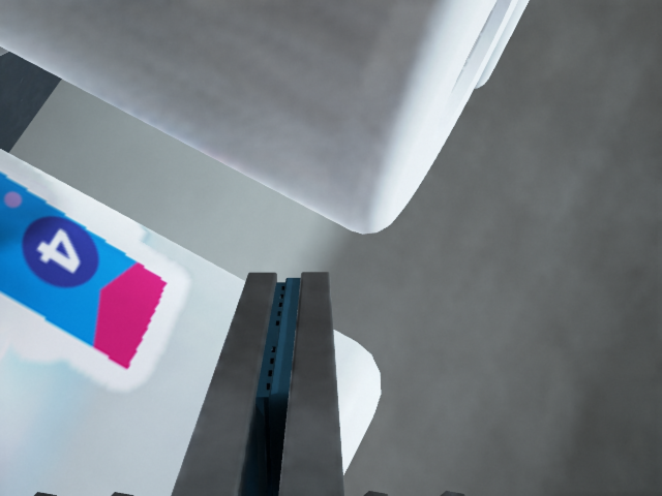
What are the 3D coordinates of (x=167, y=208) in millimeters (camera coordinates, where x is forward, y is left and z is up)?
(699, 153, 37)

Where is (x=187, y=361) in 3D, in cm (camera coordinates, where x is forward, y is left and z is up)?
(25.1, 4.8, -3.8)

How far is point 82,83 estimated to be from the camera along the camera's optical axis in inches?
7.69

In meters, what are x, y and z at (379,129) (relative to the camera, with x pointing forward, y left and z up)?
(0.153, -0.010, 0.024)

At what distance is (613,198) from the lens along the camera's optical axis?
704mm

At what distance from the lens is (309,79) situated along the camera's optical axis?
0.153 meters

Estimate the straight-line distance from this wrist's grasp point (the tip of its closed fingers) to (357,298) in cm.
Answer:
52.3

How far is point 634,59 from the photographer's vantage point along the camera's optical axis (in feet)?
2.440

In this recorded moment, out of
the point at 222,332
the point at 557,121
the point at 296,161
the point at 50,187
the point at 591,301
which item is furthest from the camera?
the point at 557,121

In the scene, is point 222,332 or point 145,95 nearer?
point 145,95

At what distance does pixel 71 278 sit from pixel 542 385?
1.630 feet

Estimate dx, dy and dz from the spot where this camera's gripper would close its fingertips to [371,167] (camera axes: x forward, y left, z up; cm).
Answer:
(0.4, -1.7, 3.3)

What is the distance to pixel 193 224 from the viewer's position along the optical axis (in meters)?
0.695

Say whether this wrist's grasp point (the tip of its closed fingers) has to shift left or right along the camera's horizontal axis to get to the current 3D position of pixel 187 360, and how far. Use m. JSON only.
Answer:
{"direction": "left", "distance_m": 0.039}

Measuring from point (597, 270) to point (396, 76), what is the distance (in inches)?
23.20

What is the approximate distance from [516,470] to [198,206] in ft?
1.212

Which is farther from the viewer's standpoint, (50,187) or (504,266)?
(504,266)

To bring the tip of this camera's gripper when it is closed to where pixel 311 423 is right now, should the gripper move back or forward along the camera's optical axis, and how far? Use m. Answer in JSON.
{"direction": "back", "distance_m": 0.055}

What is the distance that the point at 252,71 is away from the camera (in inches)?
6.20

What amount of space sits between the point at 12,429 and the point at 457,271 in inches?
19.60

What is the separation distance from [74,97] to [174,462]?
0.572 metres

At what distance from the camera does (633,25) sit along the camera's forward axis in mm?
754

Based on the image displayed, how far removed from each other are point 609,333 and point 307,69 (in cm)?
58.8

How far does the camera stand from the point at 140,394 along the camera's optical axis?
24.5 cm

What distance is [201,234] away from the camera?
69.3 cm

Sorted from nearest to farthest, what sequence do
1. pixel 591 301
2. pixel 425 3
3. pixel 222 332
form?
1. pixel 425 3
2. pixel 222 332
3. pixel 591 301

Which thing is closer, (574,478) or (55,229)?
(55,229)
